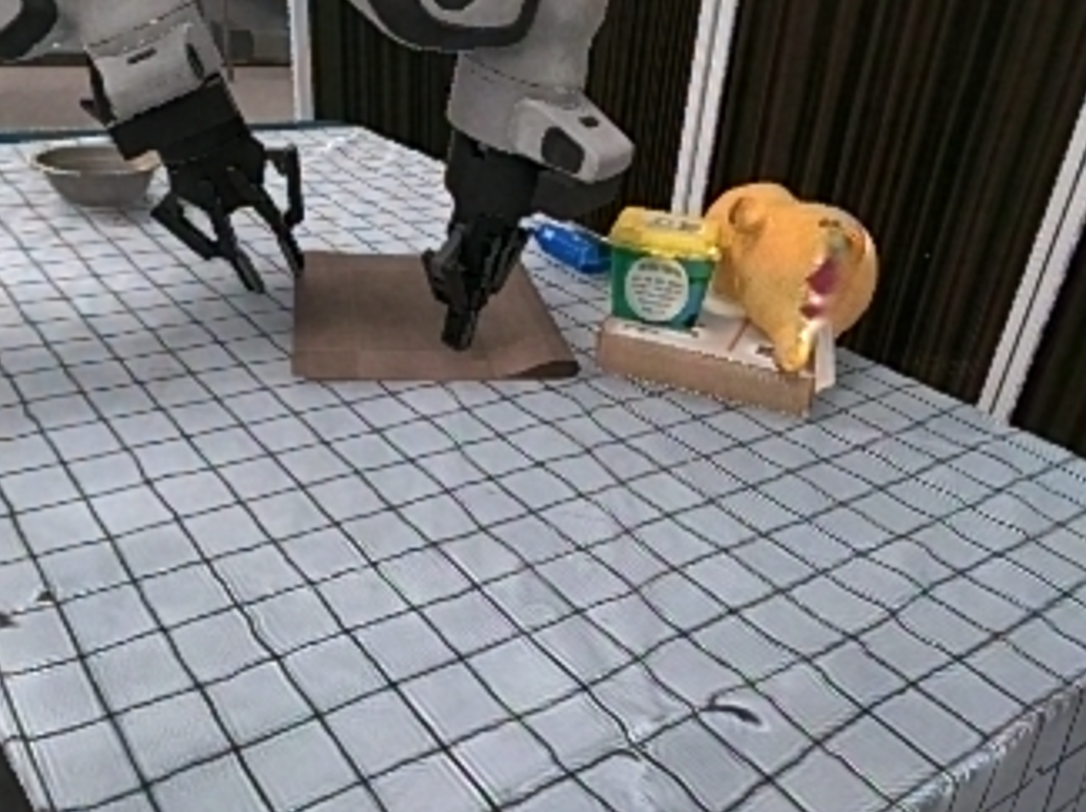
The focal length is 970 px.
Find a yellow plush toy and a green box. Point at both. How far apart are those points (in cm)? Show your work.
Yellow plush toy: pixel (790, 258), depth ≈ 70.4 cm
Green box: pixel (656, 285), depth ≈ 76.8 cm
Difference across the image ≈ 9.3 cm
Depth difference = 76.8 - 70.4 = 6.4 cm
Distance = √(difference across the image² + depth difference²) = √(9.3² + 6.4²) = 11.3 cm
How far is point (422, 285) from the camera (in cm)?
91.4
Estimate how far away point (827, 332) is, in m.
0.725
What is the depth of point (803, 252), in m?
0.692
